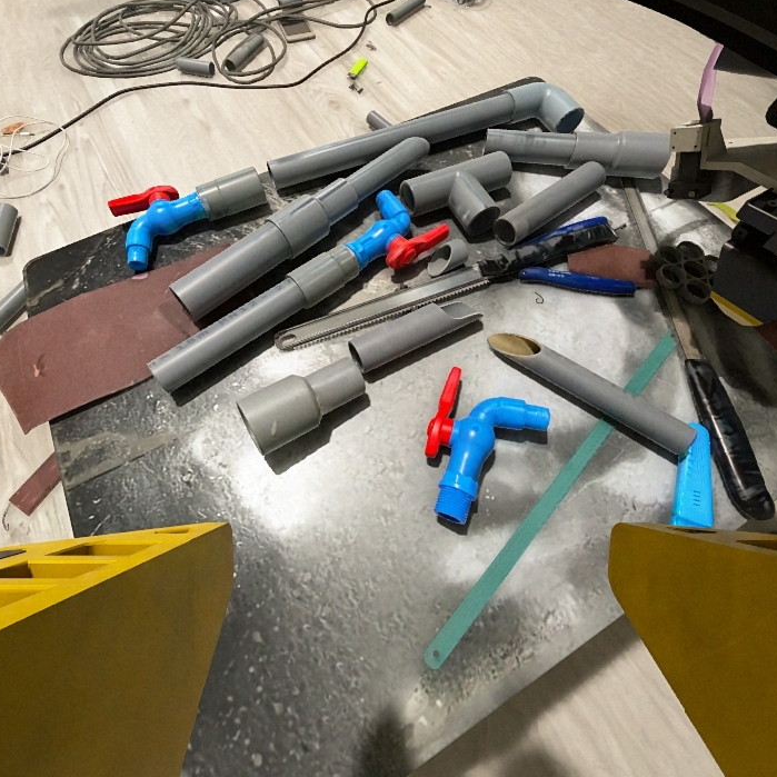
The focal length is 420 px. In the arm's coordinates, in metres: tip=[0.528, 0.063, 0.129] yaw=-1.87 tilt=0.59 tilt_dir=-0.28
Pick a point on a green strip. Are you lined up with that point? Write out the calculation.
Green strip: at (545, 511)
Where the gripper would land: (375, 559)
Offset right in the image ≈ 0.114 m
Offset up in the image ≈ 0.029 m
Image right, in the arm's axes = (cos(yaw), sin(yaw)) = (cos(-1.87), sin(-1.87)) = (-0.295, -0.956)
Image up, in the arm's axes = (-sin(yaw), cos(yaw)) = (0.956, -0.295)
Move = offset right · image right + offset up · image up = 0.114 · (-0.295, -0.956) + 0.029 · (0.956, -0.295) = (-0.006, -0.118) m
Target = tip + move = (0.528, 0.063) + (-0.006, -0.118) = (0.522, -0.055) m
Distance to move = √((-0.006)² + (-0.118)²) = 0.118 m
Lined up (within 0.02 m)? 0.118 ≥ 0.02, so no
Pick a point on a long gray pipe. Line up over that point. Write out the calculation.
Long gray pipe: at (251, 251)
Where the gripper would land: (375, 559)
Offset right in the image ≈ -0.095 m
Offset up in the image ≈ 0.223 m
Image right, in the arm's axes = (cos(yaw), sin(yaw)) = (cos(-1.87), sin(-1.87)) = (-0.295, -0.956)
Image up, in the arm's axes = (-sin(yaw), cos(yaw)) = (0.956, -0.295)
Move = offset right · image right + offset up · image up = -0.095 · (-0.295, -0.956) + 0.223 · (0.956, -0.295) = (0.241, 0.025) m
Target = tip + move = (0.528, 0.063) + (0.241, 0.025) = (0.769, 0.088) m
Distance to move = √(0.241² + 0.025²) = 0.242 m
Lined up before moving (within 0.02 m)? 0.242 ≥ 0.02, so no
